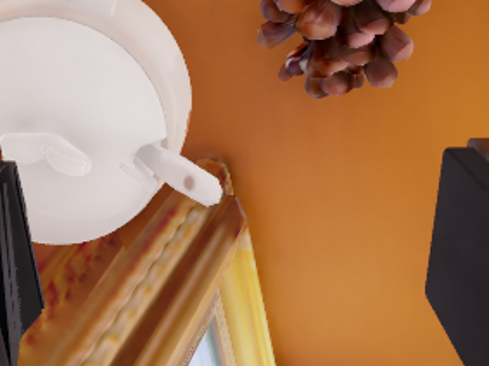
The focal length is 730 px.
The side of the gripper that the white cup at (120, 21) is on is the left.
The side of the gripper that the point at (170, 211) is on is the left.
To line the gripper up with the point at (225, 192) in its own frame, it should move 5 millimeters right and 77 millimeters down.
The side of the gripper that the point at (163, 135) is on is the left.
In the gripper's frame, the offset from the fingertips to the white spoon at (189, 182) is 9 millimeters left, 42 millimeters down and 129 millimeters forward.
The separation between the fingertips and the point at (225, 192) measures 225 millimeters.
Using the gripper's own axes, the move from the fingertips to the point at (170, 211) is 17 millimeters left, 71 millimeters down and 176 millimeters forward.
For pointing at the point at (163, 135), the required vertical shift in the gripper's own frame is down.
